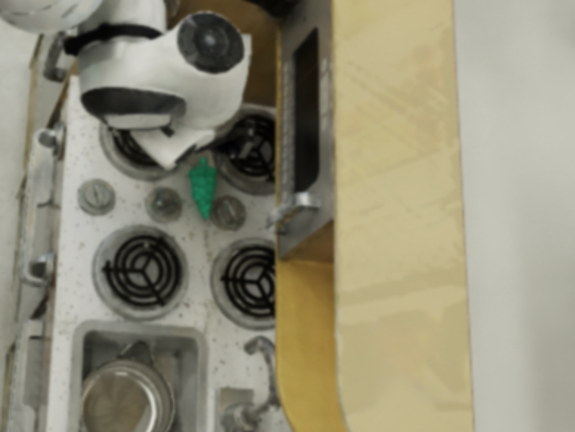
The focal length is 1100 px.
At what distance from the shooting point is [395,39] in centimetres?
126.2

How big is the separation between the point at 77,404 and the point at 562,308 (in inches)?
52.77

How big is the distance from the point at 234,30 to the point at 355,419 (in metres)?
0.414

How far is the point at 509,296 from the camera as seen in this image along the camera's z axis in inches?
94.13

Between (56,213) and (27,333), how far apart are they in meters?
0.176

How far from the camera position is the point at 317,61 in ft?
4.262

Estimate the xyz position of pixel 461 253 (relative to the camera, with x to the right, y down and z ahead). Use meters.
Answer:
(0.193, 0.042, 1.207)

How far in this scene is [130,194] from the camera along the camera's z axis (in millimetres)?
1542

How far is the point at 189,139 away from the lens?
1228 mm

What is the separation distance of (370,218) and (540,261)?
135.9cm

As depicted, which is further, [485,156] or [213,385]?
[485,156]

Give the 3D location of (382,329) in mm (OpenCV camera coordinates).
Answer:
(99, 118, 1144)

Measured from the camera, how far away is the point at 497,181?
97.31 inches

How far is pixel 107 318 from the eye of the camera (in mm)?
1476

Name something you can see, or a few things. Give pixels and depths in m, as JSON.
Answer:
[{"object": "green grapes", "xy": [206, 176], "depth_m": 1.549}, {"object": "microwave door", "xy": [308, 108], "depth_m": 1.308}, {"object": "silver pot", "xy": [107, 420], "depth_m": 1.501}]

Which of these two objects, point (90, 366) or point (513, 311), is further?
point (513, 311)

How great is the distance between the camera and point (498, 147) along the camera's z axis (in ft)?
8.208

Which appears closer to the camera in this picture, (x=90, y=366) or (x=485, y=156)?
(x=90, y=366)
